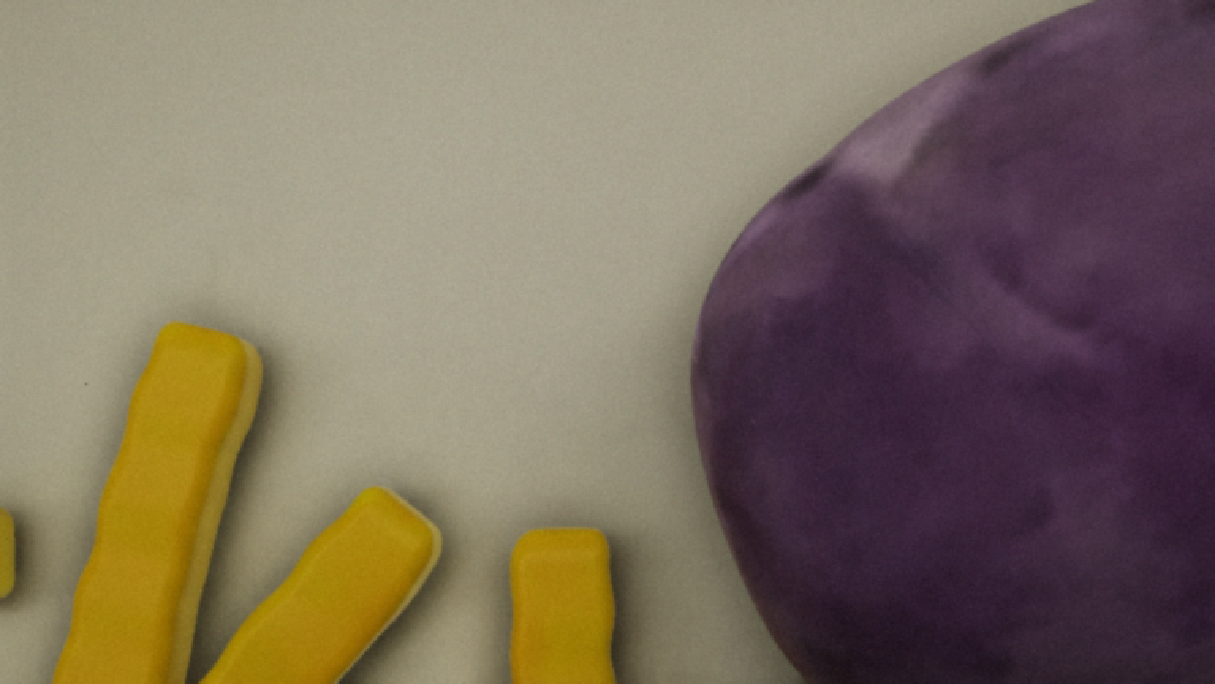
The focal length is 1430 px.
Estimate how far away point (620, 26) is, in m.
0.18
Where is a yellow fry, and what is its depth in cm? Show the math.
Position in the image: (328, 611)
Edge pixels: (286, 578), (368, 648)
Apparent span = sqrt((368 - 286)^2 + (648 - 578)^2) = 108 px
True span ≈ 1.2 cm
Depth = focal length * true span / apparent span = 1430 * 1.2 / 108 = 15.9 cm
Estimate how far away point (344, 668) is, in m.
0.16
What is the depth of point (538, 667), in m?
0.16
